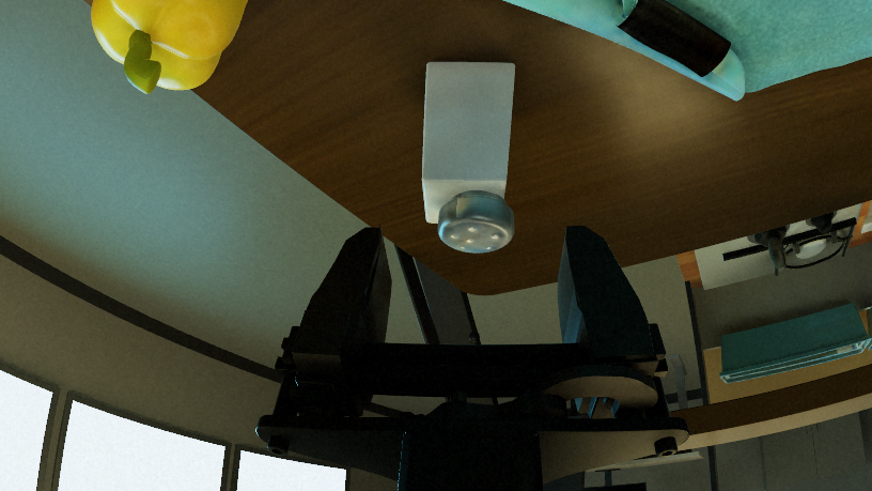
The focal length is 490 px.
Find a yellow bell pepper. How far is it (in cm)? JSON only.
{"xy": [168, 44], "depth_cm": 11.1}
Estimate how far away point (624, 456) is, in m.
0.104
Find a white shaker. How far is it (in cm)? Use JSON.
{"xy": [460, 204], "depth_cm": 16.0}
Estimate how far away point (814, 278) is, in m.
0.706
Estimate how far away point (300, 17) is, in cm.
16.8
